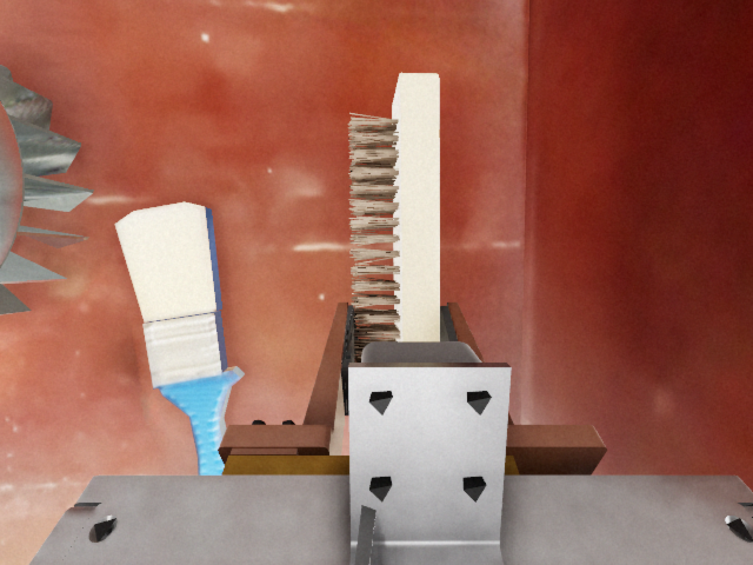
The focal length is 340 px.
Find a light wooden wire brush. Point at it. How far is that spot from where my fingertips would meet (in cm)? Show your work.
Where the fingertips would meet: at (396, 328), depth ~ 14.8 cm
Light wooden wire brush: at (424, 297), depth ~ 13.6 cm
Ahead = object depth - fingertip depth = 13.6 - 14.8 = -1.2 cm
Right of the fingertips ~ 1.0 cm
Down from the fingertips ~ -1.4 cm
Total distance = sqrt(ahead**2 + right**2 + down**2) = sqrt((-1.2)**2 + 1.0**2 + (-1.4)**2) = 2.1 cm
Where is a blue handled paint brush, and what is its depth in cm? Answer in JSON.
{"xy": [187, 270], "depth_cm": 17.1}
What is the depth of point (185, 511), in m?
0.069
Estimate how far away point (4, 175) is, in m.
0.134
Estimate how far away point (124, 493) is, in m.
0.071
